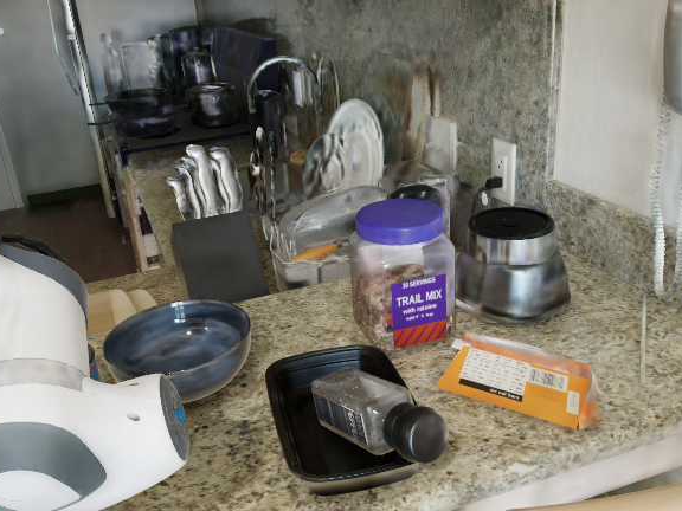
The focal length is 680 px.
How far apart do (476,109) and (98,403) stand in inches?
41.00

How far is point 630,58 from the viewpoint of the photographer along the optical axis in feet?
3.184

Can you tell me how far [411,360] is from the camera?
0.890 meters

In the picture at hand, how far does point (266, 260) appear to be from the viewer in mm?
1494

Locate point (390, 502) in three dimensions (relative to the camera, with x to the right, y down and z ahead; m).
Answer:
(0.047, 0.239, 0.664)

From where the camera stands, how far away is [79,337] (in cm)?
48.9

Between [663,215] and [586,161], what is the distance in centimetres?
16.7

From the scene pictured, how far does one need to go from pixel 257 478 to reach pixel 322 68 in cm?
161.3

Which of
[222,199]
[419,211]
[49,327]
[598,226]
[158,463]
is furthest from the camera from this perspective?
[222,199]

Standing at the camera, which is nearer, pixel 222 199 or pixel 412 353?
pixel 412 353

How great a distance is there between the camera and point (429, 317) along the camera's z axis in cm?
89.6

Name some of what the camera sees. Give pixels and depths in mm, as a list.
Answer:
- knife (205, 180): 1165 mm
- orange package (506, 363): 806 mm
- clear jar (411, 312): 885 mm
- dark blue bowl (186, 353): 921 mm

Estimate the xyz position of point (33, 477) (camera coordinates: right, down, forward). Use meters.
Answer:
(-0.196, 0.142, 0.426)

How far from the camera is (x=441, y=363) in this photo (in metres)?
0.878

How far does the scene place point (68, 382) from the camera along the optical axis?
0.450 meters

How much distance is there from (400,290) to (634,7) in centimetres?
50.3

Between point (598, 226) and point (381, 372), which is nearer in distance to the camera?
point (381, 372)

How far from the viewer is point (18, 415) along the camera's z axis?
41.5 centimetres
